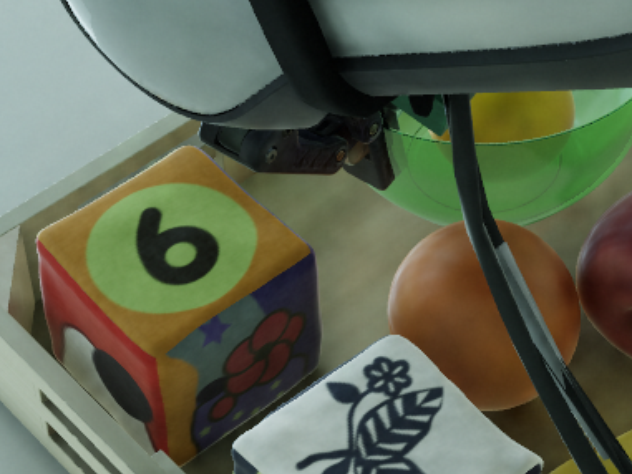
1. I want to know how far the multicoloured toy cube at [183, 290] is from the camera.
A) 33.8 inches
B) 64.6 inches
C) 236.6 inches
D) 123.7 inches
A
2. I want to know how far point [523, 343] is from the camera.
A) 22.8 inches
B) 8.9 inches
C) 36.5 inches
D) 14.3 inches
A
3. I want to know how far point [115, 171] is from the camera.
A) 21.9 inches
B) 37.1 inches
B
4. I want to know how far point [299, 352] is from the camera.
A) 56.2 inches
B) 88.7 inches
C) 22.6 inches
D) 35.6 inches
D
5. I want to know how far point [254, 10] is from the camera.
A) 12.8 inches
B) 21.0 inches
B
6. I want to know how far point [576, 347] is from the camera.
A) 55.1 inches
B) 36.7 inches
B
7. What's the as-the-crow-flies distance from point [523, 343] to the multicoloured toy cube at [183, 290]?
A) 18.3 inches
B) 11.6 inches
B
